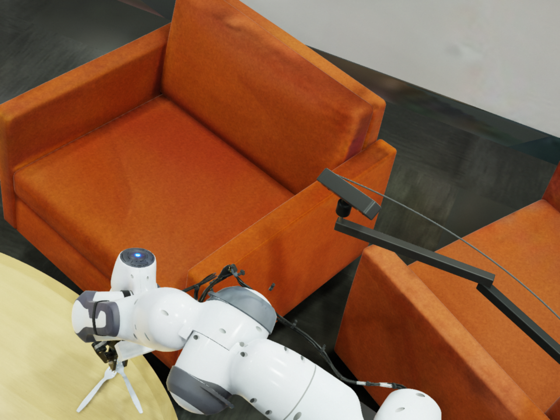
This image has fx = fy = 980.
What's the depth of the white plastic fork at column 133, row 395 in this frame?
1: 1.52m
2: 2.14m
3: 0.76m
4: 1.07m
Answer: 2
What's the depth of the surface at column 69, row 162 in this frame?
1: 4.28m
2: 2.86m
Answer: 2
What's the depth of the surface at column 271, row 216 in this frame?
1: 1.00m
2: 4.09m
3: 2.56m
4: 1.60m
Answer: 3
